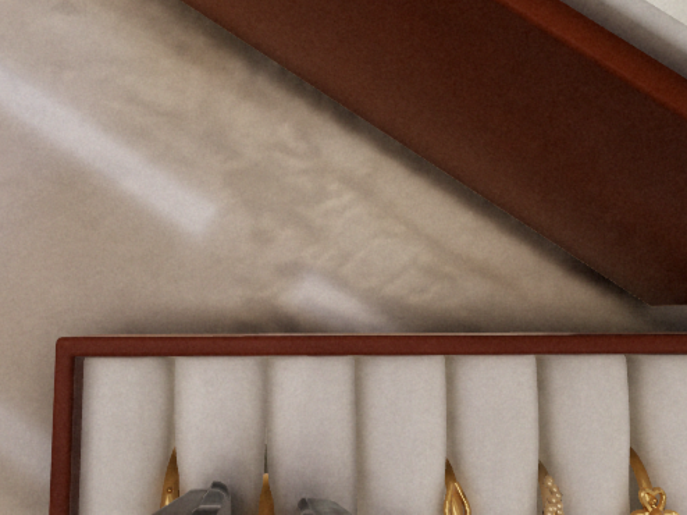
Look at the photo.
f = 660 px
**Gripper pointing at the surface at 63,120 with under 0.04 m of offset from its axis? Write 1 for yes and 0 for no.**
0

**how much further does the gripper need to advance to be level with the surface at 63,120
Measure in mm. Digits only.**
60

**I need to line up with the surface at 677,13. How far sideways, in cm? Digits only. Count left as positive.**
-8.4

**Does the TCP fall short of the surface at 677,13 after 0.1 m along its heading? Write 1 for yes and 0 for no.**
0

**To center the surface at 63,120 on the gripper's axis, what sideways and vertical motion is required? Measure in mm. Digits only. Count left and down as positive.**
40, -35

